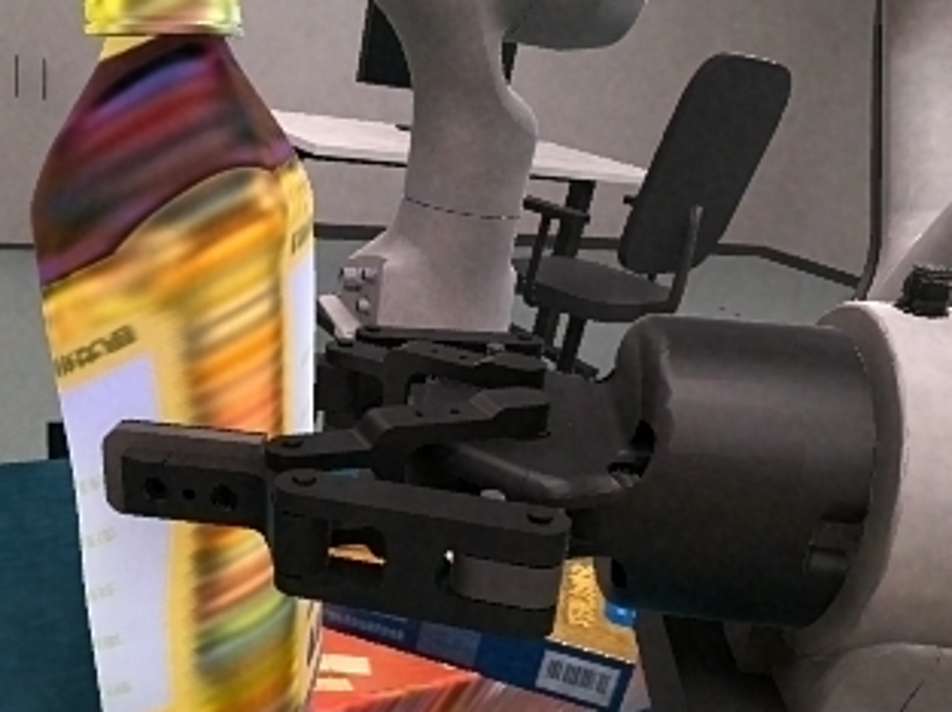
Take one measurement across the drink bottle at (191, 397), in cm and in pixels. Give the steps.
Physical size ≈ 6.2 cm
Opposite edges: (60, 401), (312, 395)
Size in pixels = √((312 − 60)² + (401 − 395)²) = 252 px
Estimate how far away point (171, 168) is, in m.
0.19
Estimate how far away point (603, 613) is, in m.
0.38
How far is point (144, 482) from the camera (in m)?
0.21
